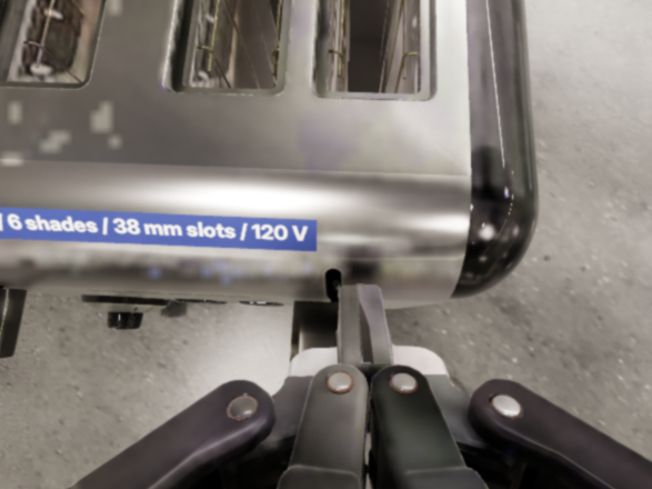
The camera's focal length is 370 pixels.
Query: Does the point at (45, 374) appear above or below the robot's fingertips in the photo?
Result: Below
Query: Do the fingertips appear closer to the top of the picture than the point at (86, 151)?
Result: No
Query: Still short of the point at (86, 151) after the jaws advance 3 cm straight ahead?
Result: No
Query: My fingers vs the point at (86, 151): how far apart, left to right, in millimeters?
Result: left by 86
